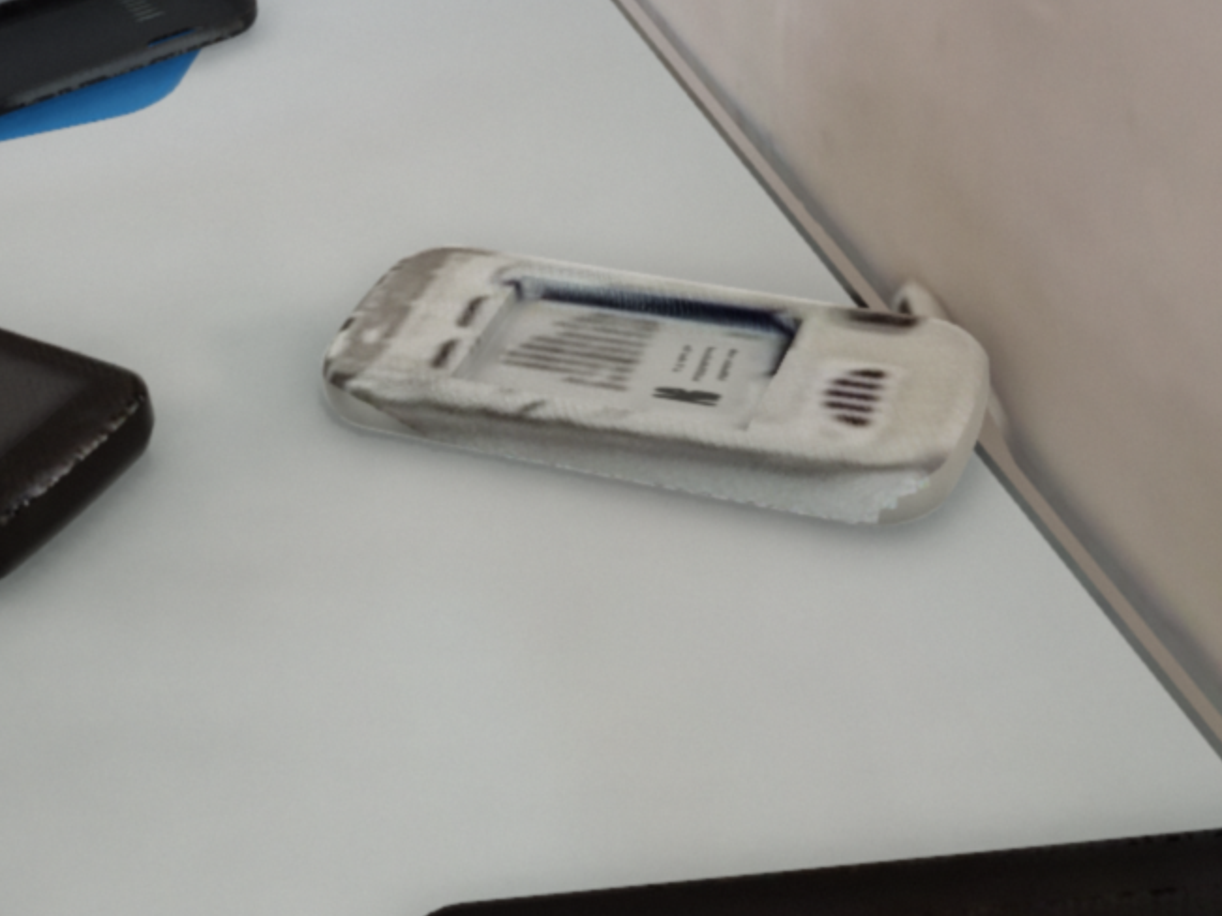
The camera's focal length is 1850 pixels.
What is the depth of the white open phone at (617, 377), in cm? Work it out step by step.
Real size ≈ 11.9 cm
Opposite edges: (336, 333), (977, 434)
Size in pixels = √((977 - 336)² + (434 - 333)²) = 649 px
Distance from the camera = focal length × real size / size in pixels = 1850 × 11.9 / 649 = 33.9 cm
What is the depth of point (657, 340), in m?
0.345
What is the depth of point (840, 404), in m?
0.319
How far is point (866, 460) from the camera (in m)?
0.307
